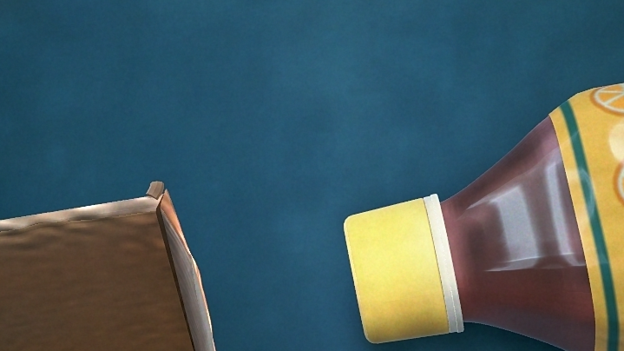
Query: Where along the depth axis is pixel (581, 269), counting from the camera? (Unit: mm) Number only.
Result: 549
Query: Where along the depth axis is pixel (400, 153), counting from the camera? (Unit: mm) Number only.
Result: 620
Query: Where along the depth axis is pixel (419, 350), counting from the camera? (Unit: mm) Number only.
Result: 601
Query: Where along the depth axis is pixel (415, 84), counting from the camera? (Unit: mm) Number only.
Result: 627
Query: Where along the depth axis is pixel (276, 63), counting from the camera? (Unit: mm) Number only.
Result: 632
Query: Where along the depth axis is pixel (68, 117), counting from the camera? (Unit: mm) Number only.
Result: 632
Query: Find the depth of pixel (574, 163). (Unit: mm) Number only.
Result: 554
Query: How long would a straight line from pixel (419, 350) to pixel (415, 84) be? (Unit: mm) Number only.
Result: 69
